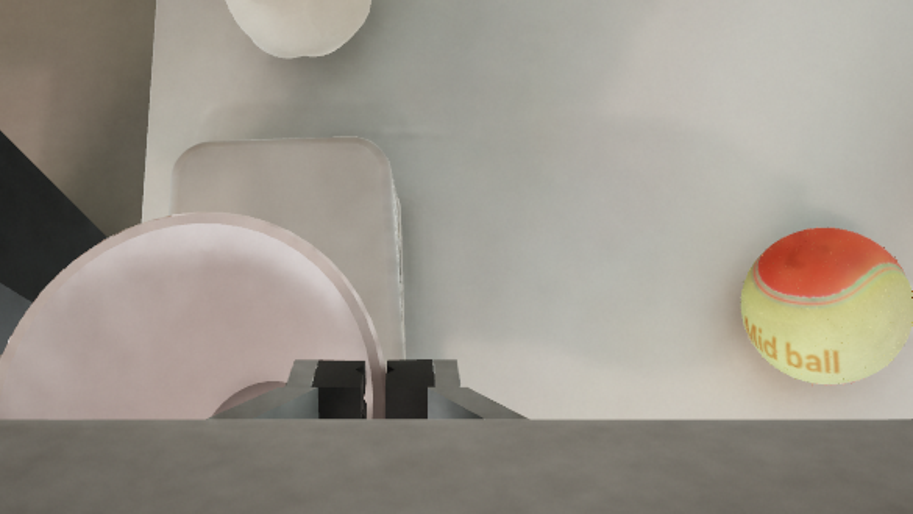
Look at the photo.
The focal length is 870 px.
Horizontally, the tennis ball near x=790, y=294 is offset from the gripper to the right.
The remaining forward travel before the fingers are even with the tennis ball is 0.16 m.
